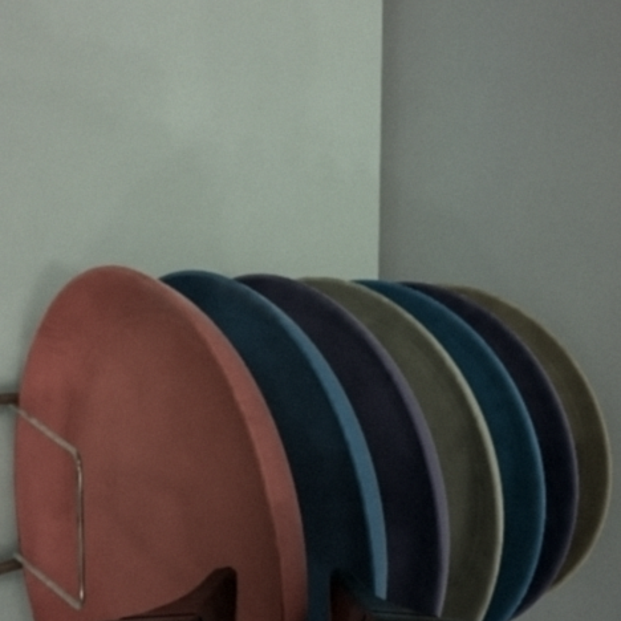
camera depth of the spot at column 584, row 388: 30 cm.
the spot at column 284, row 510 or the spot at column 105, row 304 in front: The spot at column 284, row 510.
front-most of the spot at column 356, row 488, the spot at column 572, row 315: The spot at column 356, row 488.
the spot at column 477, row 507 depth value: 24 cm.
